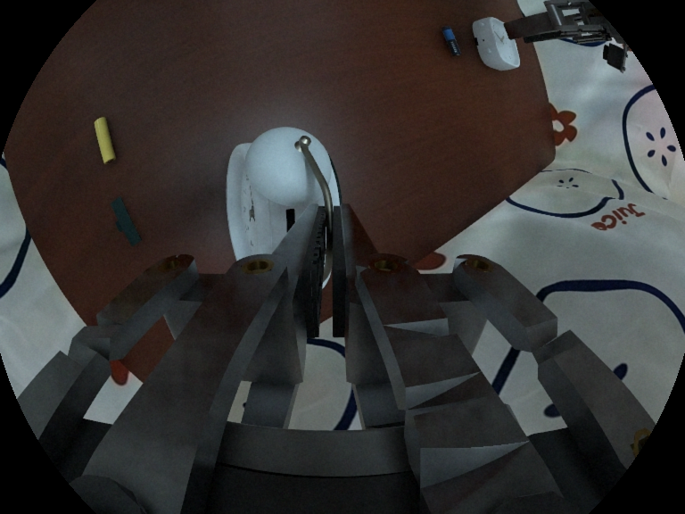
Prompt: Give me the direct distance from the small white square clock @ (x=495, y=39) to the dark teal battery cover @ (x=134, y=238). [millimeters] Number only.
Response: 553

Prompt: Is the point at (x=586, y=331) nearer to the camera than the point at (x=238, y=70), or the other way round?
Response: point at (x=586, y=331)

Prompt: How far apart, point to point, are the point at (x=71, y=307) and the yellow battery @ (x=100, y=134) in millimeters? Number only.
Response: 226

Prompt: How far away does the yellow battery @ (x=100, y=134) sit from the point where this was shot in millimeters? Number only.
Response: 131

